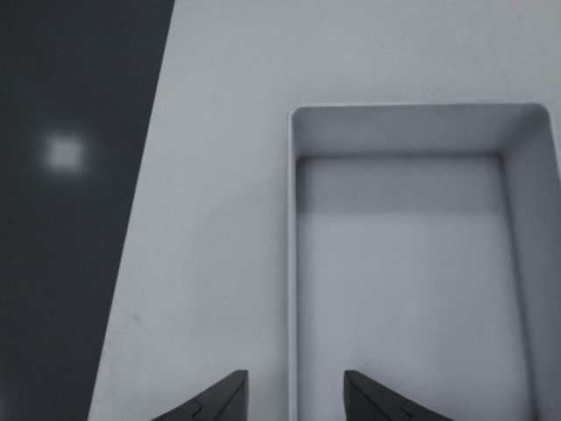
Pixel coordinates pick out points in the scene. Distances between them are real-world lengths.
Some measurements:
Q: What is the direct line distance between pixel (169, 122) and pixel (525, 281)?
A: Measured point to point, pixel (169, 122) and pixel (525, 281) are 0.188 meters apart.
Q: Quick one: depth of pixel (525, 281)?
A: The estimated depth of pixel (525, 281) from the camera is 0.232 meters.
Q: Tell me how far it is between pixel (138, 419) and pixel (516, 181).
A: The Euclidean distance from pixel (138, 419) to pixel (516, 181) measures 0.200 meters.
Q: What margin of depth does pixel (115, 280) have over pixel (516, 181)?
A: Pixel (115, 280) is more remote from the camera than pixel (516, 181) by 0.764 meters.
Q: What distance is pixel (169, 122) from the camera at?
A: The camera is separated from pixel (169, 122) by 0.275 meters.
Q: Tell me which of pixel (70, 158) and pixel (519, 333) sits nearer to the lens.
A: Between pixel (70, 158) and pixel (519, 333), the one that comes first in depth is pixel (519, 333).
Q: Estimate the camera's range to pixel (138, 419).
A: In this image, the depth of pixel (138, 419) is roughly 0.233 meters.
